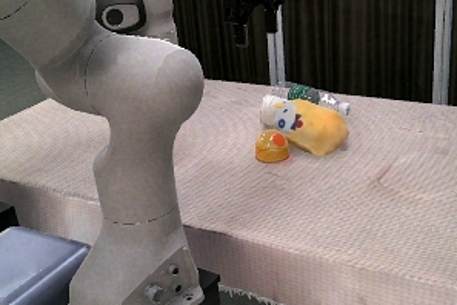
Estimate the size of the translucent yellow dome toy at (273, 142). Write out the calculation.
Actual span ≈ 7.0 cm
Edge pixels: (273, 129), (273, 163)
Span in the image = 163 − 129 = 34 px
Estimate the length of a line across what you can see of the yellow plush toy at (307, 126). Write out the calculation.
Actual span ≈ 16.0 cm
Edge pixels: (275, 115), (345, 140)
Span in the image = √((345 − 275)² + (140 − 115)²) = 74 px
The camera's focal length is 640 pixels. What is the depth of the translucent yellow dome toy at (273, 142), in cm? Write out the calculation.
Distance = focal length × actual span ÷ span in the image = 640 × 7.0 ÷ 34 = 131.8 cm
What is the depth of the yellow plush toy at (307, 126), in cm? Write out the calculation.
Distance = focal length × actual span ÷ span in the image = 640 × 16.0 ÷ 74 = 138.4 cm
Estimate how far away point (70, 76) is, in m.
0.802
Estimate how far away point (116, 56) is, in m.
0.783
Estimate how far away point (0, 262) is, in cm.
103.2
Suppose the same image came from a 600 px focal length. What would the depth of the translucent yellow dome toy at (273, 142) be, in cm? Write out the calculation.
Distance = focal length × actual span ÷ span in the image = 600 × 7.0 ÷ 34 = 123.5 cm
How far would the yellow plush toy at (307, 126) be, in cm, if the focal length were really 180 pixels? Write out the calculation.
Distance = focal length × actual span ÷ span in the image = 180 × 16.0 ÷ 74 = 38.9 cm
